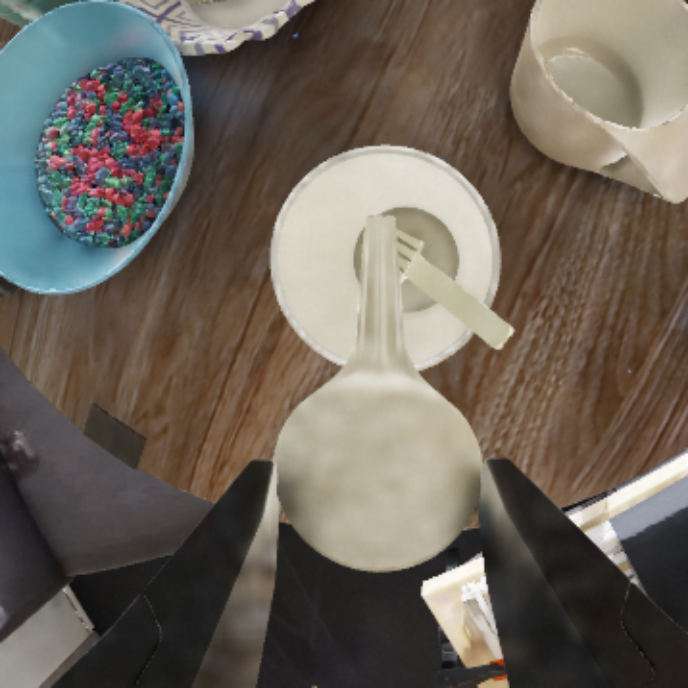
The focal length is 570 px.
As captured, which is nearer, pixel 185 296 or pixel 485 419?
pixel 485 419

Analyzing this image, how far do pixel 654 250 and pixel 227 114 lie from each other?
26.9 cm

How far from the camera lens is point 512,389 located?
32.5 cm

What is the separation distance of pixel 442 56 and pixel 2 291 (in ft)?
1.064

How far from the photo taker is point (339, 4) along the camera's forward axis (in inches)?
12.15

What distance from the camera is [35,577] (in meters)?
1.173

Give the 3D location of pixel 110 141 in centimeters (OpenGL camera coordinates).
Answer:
(-14.5, 12.7, -32.2)

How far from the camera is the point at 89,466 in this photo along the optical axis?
45.97 inches

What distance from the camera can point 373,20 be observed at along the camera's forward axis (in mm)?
307

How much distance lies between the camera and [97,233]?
0.341m

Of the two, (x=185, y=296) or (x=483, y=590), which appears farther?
(x=483, y=590)

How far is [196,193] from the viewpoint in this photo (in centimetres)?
34.3

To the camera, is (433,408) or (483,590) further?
(483,590)

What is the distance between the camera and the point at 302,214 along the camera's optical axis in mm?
233

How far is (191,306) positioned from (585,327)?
24.0cm

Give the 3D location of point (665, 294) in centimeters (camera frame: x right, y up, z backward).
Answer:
(18.8, 3.0, -29.9)

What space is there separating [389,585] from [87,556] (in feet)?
2.628

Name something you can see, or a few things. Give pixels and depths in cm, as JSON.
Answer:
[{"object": "blue bowl", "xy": [100, 125], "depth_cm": 33.0}, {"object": "cream spoon", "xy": [368, 454], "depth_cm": 9.2}, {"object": "cream container", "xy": [596, 56], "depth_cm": 27.8}]
